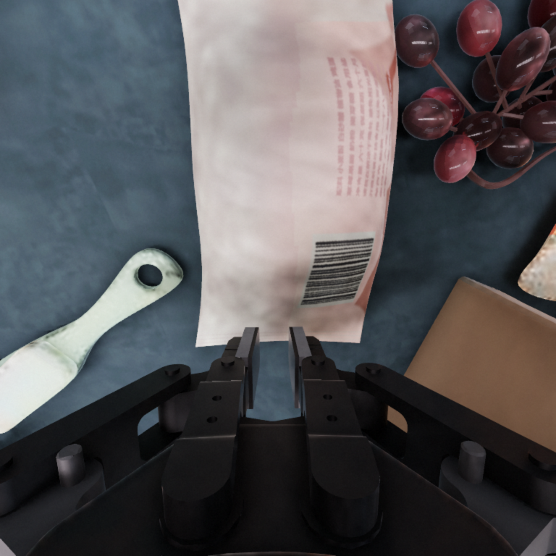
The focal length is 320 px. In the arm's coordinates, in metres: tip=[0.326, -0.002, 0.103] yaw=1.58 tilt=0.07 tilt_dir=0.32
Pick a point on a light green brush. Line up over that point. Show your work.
Light green brush: pixel (36, 359)
Spot straight below the gripper: (273, 330)
Gap right in the image ≈ -0.133 m
Gap up in the image ≈ -0.017 m
Image right, in the arm's axes = (cos(yaw), sin(yaw)) = (cos(1.58), sin(1.58)) = (-0.009, 1.000)
Image up, in the arm's axes = (-sin(yaw), cos(yaw)) = (-1.000, -0.009)
Move = gap right × image right + gap up × image up = -0.133 × (-0.009, 1.000) + (-0.017) × (-1.000, -0.009) = (0.018, -0.133) m
Target = tip + move = (0.326, -0.002) + (0.018, -0.133) = (0.344, -0.135) m
Distance to move = √(0.018² + (-0.133)²) = 0.134 m
Already lined up (within 0.02 m)? 0.134 ≥ 0.02, so no
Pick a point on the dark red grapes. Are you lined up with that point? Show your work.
Dark red grapes: pixel (489, 133)
Spot straight below the gripper: (273, 330)
Gap right in the image ≈ 0.101 m
Gap up in the image ≈ 0.101 m
Image right, in the arm's axes = (cos(yaw), sin(yaw)) = (cos(1.58), sin(1.58)) = (-0.009, 1.000)
Image up, in the arm's axes = (-sin(yaw), cos(yaw)) = (-1.000, -0.009)
Move = gap right × image right + gap up × image up = 0.101 × (-0.009, 1.000) + 0.101 × (-1.000, -0.009) = (-0.102, 0.100) m
Target = tip + move = (0.326, -0.002) + (-0.102, 0.100) = (0.224, 0.098) m
Distance to move = √((-0.102)² + 0.100²) = 0.143 m
Lined up (within 0.02 m)? 0.143 ≥ 0.02, so no
